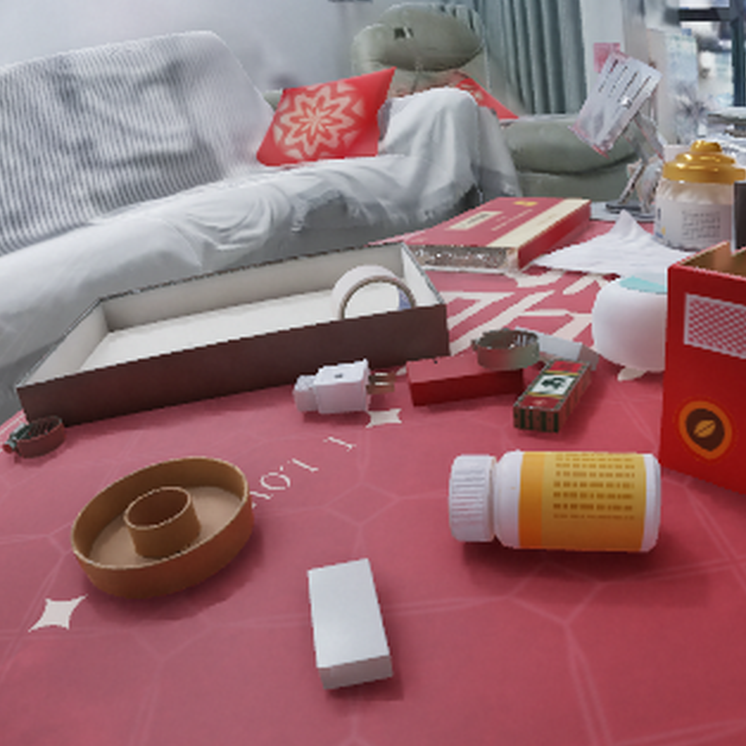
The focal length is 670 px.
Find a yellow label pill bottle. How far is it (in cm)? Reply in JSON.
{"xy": [557, 488], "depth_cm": 22.9}
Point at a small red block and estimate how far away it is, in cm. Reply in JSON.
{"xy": [457, 386], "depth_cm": 36.5}
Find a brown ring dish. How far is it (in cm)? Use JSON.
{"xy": [160, 545], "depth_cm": 26.5}
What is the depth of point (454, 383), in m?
0.364
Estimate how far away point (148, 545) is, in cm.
26.4
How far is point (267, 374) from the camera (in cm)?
40.9
